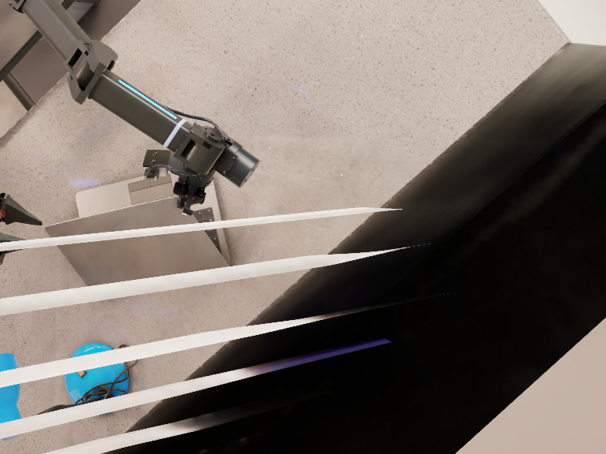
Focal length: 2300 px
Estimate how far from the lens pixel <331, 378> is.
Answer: About 17.2 ft from the camera.
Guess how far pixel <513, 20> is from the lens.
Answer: 13.7 ft.
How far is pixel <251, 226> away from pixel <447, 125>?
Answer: They're about 1.5 ft apart.
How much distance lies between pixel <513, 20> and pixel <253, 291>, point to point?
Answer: I get 2.4 ft.
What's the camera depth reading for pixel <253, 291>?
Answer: Estimated at 14.5 ft.
